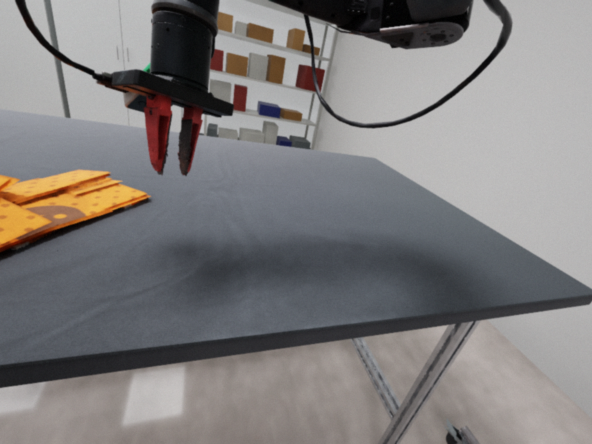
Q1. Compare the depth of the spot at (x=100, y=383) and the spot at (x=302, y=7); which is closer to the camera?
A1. The spot at (x=302, y=7)

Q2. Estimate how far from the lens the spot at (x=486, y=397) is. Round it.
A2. Around 50 inches

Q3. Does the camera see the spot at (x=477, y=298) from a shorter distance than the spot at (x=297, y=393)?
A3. Yes

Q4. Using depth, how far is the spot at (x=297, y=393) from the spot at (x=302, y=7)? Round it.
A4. Around 50 inches

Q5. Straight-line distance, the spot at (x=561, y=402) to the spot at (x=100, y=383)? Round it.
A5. Around 81 inches

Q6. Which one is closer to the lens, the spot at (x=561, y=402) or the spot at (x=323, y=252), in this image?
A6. The spot at (x=323, y=252)

